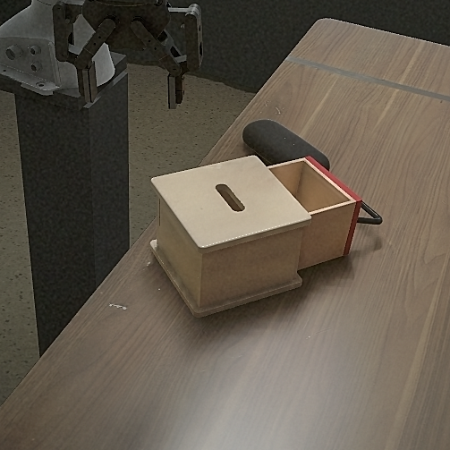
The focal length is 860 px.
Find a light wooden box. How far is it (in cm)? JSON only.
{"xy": [261, 252], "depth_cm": 103.6}
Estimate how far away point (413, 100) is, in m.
1.53
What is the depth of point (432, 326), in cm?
106.1
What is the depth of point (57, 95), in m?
1.40
